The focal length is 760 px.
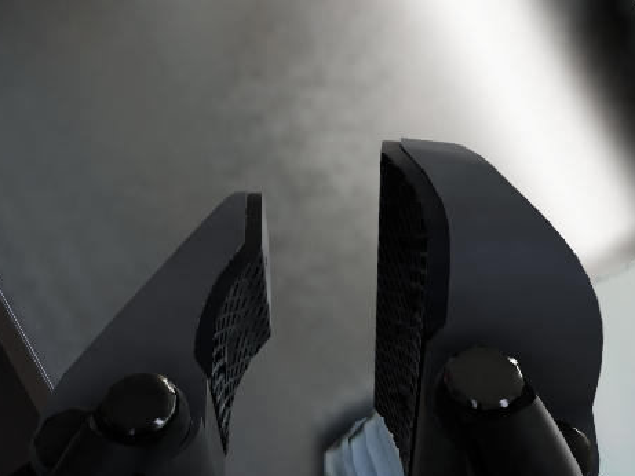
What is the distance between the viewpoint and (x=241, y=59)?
0.294m

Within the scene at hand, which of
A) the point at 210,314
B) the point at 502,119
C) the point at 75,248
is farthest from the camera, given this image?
the point at 502,119

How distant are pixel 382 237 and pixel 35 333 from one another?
0.150 meters

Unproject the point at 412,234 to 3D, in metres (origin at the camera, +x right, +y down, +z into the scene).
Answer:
(0.012, 0.000, 0.094)

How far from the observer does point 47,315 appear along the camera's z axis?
8.85 inches

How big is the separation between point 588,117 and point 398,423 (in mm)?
316

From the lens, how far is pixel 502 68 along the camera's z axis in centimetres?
37.5

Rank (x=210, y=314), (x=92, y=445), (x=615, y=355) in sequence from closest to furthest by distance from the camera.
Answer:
1. (x=92, y=445)
2. (x=210, y=314)
3. (x=615, y=355)

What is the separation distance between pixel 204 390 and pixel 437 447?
0.097 ft

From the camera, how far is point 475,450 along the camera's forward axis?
74 millimetres

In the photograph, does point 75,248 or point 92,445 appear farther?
point 75,248

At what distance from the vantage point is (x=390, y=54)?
338 millimetres

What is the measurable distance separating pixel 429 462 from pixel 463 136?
10.77 inches

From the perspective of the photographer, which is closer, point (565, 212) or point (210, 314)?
point (210, 314)

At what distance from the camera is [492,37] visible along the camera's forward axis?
0.379 metres

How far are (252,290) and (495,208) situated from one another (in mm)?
41

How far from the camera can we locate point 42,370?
0.718ft

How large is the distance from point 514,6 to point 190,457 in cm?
36.4

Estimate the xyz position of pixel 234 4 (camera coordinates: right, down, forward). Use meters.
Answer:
(-0.033, -0.093, 0.302)

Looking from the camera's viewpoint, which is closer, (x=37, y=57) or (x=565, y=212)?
(x=37, y=57)

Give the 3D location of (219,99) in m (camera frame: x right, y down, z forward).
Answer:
(-0.036, -0.052, 0.282)

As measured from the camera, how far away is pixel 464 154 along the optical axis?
0.095 meters

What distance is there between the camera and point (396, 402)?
12.4 cm
